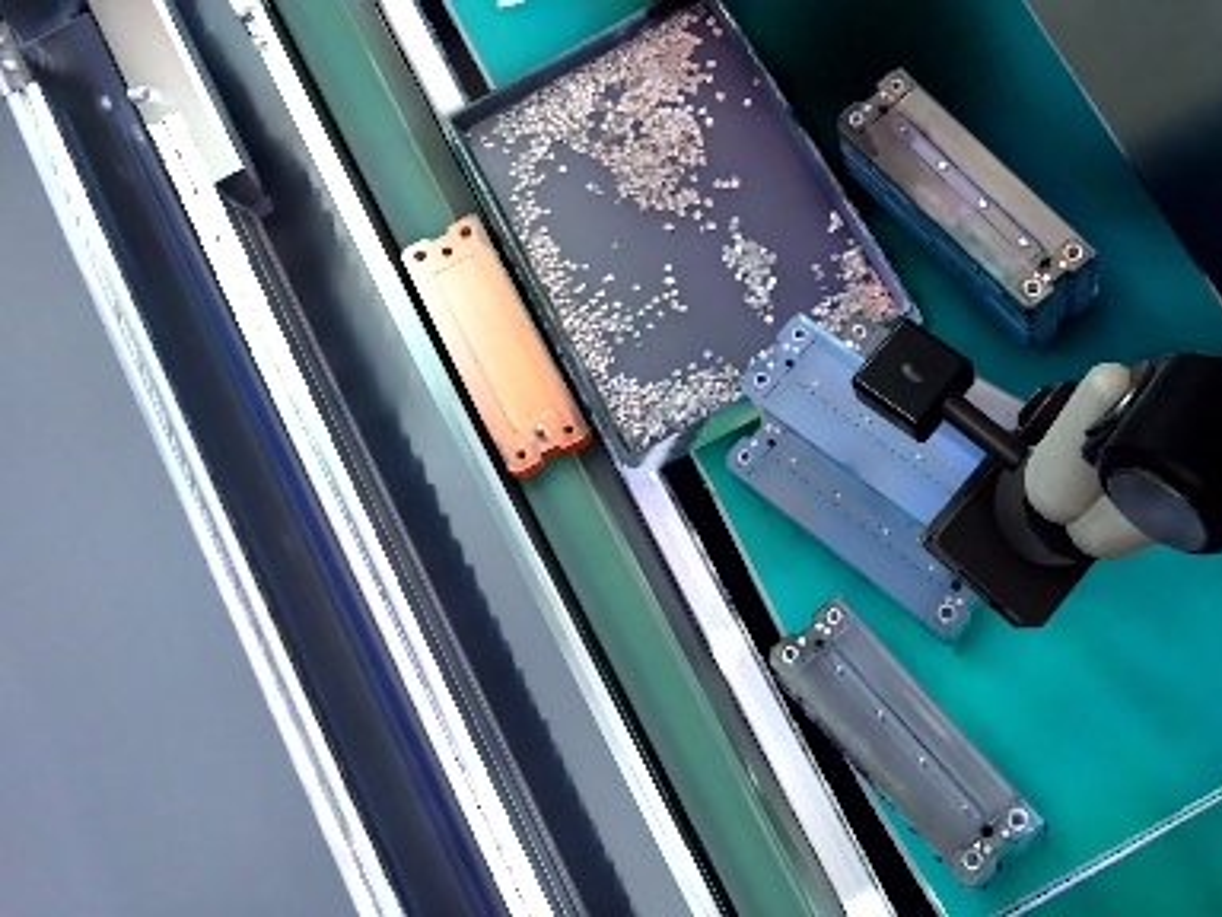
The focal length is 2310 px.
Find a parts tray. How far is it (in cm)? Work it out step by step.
Position in the image: (784, 163)
Endpoints: (535, 302), (817, 148)
Apparent size = sqrt((817 - 535)^2 + (302 - 148)^2) = 321 px
True size ≈ 19.4 cm
Depth = focal length * true size / apparent size = 2310 * 19.4 / 321 = 139.6 cm
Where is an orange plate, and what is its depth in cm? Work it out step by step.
Position in the image: (536, 425)
Endpoints: (458, 366), (534, 328)
Apparent size = sqrt((534 - 458)^2 + (366 - 328)^2) = 85 px
True size ≈ 5.1 cm
Depth = focal length * true size / apparent size = 2310 * 5.1 / 85 = 138.6 cm
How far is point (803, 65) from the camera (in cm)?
143.7
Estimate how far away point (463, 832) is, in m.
1.311
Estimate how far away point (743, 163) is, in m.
1.409
